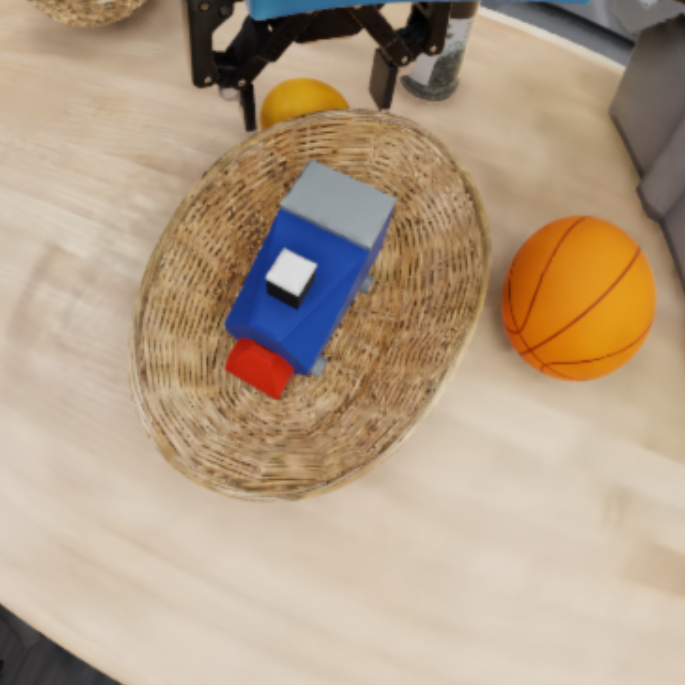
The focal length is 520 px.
the brown basket at x=398, y=389 range from camera	257 mm
straight-line distance the orange toy basketball at x=571, y=263 to pixel x=62, y=389	280 mm
the blue toy vehicle at x=303, y=239 to the brown basket at x=398, y=389 straight line	86 mm
the blue toy vehicle at x=303, y=239 observed depth	241 mm
range pixel x=646, y=209 to pixel x=30, y=201	452 mm
camera range to the orange toy basketball at x=571, y=263	241 mm
pixel x=646, y=209 depth	348 mm
